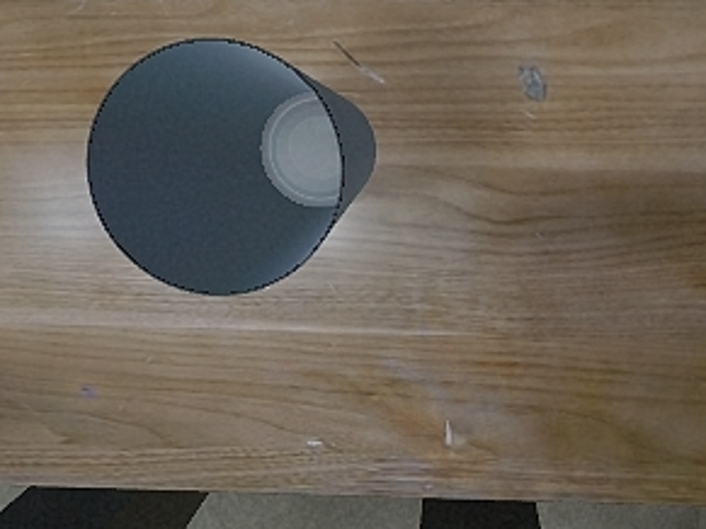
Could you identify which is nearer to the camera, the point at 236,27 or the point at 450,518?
the point at 236,27

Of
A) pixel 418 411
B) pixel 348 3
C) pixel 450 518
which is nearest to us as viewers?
pixel 348 3

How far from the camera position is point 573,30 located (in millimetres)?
352

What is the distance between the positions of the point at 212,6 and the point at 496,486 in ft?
1.135

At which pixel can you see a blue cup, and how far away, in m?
(168,185), 0.291 m

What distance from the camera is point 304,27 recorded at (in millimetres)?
378

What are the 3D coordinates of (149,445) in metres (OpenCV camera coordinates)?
(-0.126, 0.112, 0.453)

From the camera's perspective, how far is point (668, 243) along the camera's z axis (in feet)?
1.215

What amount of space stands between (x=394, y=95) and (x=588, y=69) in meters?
0.117

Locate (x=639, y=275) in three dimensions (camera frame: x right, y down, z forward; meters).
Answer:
(0.176, 0.007, 0.377)

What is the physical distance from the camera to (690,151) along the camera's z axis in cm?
35.6

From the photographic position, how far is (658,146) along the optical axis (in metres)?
0.359

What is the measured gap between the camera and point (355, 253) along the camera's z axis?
0.403m

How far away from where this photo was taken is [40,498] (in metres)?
0.899

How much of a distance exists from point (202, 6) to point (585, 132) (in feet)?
0.791

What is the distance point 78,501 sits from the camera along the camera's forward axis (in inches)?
34.92

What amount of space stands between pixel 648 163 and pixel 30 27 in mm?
381

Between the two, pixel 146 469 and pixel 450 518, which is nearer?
pixel 146 469
